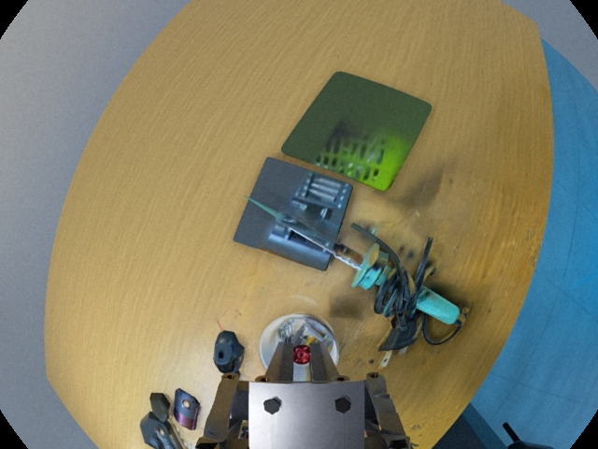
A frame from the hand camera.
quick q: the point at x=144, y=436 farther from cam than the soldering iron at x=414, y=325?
yes

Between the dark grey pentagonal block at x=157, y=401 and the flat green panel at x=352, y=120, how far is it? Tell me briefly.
Around 41.9 cm.

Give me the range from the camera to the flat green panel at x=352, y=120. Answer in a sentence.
It's 23.0 cm away.

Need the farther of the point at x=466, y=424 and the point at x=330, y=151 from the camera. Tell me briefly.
Farther: the point at x=466, y=424

